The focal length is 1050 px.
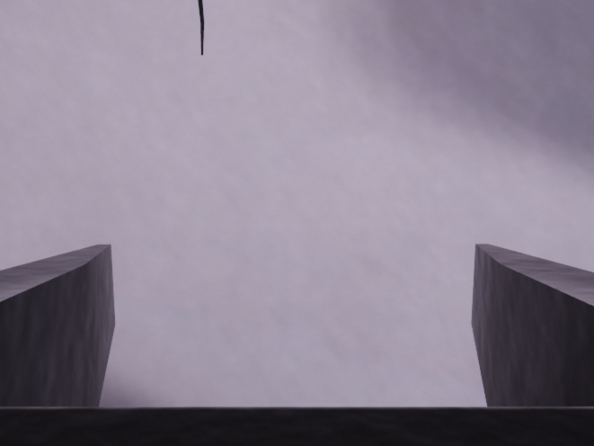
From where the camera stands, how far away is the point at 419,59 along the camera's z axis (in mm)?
262

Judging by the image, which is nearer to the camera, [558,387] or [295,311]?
[558,387]

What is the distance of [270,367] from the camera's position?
0.24 meters

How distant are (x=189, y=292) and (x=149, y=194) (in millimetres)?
26

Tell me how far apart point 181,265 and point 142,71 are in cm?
5.1

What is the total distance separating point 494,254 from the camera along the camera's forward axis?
0.12 m

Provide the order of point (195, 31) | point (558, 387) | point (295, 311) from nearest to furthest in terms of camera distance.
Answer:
point (558, 387) → point (295, 311) → point (195, 31)

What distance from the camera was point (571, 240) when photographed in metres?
0.25

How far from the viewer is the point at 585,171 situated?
0.25 meters

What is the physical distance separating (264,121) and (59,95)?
0.05m

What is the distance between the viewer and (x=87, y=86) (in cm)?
26.0

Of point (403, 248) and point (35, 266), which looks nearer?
point (35, 266)

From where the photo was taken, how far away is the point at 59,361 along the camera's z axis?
102mm

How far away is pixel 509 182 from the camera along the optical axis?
0.25 meters

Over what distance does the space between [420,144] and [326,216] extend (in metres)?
0.03

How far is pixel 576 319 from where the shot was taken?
90mm

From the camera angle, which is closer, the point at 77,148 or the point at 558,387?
the point at 558,387

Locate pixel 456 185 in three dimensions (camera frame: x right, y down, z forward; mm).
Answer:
(38, -9, 253)

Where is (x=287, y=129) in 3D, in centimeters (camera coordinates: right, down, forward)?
(-0.2, -2.3, 25.7)

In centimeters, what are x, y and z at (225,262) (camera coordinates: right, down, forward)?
(-1.7, 0.9, 24.7)

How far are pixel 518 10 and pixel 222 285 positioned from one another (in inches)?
4.03

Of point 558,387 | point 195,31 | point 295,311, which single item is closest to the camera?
point 558,387

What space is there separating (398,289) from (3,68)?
0.366 ft
